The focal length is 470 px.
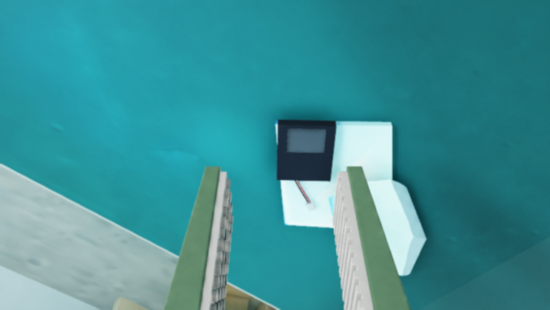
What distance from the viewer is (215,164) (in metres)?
0.221

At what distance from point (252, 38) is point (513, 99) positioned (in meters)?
0.111

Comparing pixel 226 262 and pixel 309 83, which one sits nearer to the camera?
pixel 226 262

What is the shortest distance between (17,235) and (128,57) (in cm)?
138.7

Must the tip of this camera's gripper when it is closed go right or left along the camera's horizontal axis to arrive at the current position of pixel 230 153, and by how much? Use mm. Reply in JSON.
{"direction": "left", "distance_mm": 23}

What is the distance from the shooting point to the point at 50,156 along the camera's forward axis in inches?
8.68

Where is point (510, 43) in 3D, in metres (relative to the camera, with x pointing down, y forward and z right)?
(-0.043, 0.181, 0.090)

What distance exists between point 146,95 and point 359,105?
90 millimetres

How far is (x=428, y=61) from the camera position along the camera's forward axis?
0.186m

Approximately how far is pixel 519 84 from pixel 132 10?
0.155 meters

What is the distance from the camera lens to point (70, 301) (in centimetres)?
152.5

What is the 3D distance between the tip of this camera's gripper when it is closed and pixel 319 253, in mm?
115

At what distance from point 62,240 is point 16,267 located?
219 mm

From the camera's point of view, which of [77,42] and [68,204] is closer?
[77,42]

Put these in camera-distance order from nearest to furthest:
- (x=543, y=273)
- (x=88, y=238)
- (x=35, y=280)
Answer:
(x=543, y=273)
(x=88, y=238)
(x=35, y=280)

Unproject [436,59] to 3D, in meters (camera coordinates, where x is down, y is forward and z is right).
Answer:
(-0.037, 0.186, 0.064)

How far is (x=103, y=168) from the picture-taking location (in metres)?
0.224

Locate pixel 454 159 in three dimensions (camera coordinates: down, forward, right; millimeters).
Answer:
(2, 216, 82)

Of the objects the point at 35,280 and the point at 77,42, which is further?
the point at 35,280

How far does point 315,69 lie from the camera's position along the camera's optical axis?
0.623ft

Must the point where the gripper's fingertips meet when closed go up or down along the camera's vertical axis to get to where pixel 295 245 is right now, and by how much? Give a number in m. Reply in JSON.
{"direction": "down", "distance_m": 0.035}

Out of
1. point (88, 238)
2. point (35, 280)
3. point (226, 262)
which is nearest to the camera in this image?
point (226, 262)

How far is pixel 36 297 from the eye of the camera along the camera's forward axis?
1462 millimetres

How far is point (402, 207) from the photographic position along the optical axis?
218 mm

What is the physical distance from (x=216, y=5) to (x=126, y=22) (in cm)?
3.6

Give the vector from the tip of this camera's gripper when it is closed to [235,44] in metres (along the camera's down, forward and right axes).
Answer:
(-0.057, 0.032, -0.018)

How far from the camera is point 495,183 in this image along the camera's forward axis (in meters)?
0.224
